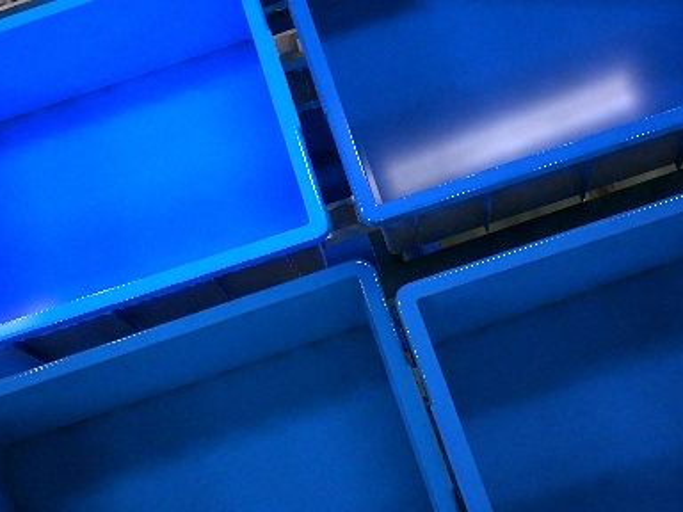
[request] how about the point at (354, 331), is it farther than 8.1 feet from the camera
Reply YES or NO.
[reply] NO.
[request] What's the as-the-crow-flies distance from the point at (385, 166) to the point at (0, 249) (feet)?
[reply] Around 1.5 feet.
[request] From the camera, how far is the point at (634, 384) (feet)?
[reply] Around 3.8 feet.
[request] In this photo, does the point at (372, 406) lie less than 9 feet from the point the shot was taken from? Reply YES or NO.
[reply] YES.
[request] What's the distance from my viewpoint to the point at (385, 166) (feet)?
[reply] Around 4.1 feet.
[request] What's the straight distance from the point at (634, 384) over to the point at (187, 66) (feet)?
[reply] Around 2.1 feet.
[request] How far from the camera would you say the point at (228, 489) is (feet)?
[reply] Around 3.8 feet.
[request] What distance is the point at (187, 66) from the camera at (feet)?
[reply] Around 4.4 feet.
